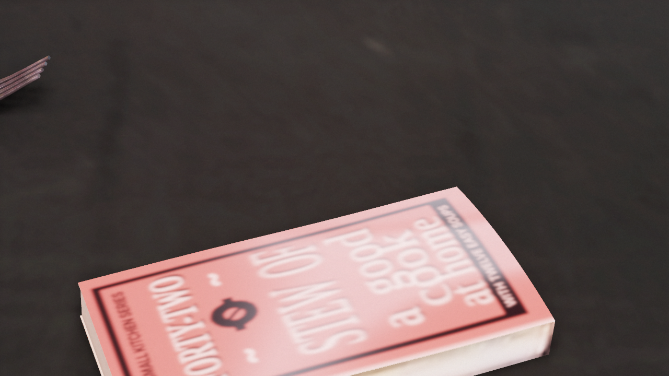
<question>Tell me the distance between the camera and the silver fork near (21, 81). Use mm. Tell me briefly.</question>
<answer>Depth: 768 mm.</answer>
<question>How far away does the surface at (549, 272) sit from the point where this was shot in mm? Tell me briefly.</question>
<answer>Maybe 705 mm.</answer>
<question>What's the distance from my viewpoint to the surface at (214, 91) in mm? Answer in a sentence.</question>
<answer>It's roughly 801 mm from the lens.</answer>
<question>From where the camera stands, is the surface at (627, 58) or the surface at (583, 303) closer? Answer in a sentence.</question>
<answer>It looks like the surface at (583, 303) is nearer.</answer>
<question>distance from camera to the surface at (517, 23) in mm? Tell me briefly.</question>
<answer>863 mm, roughly.</answer>
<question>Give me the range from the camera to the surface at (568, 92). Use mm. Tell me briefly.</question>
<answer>Around 815 mm.</answer>
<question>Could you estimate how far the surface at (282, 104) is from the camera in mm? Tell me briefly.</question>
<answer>About 795 mm.</answer>
